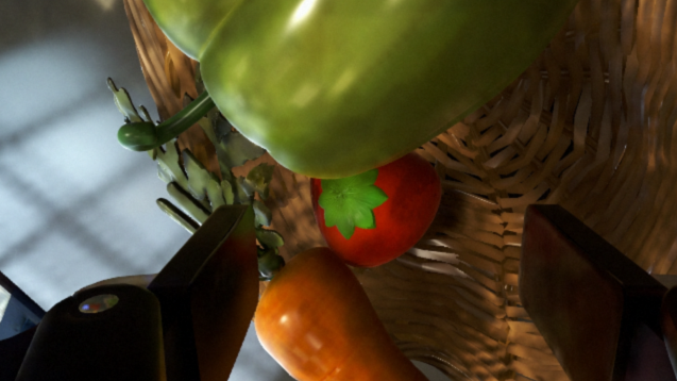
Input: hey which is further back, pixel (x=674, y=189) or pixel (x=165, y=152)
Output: pixel (x=165, y=152)
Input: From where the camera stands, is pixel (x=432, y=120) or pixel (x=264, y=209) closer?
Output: pixel (x=432, y=120)
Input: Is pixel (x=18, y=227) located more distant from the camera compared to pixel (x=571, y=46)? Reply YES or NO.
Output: YES
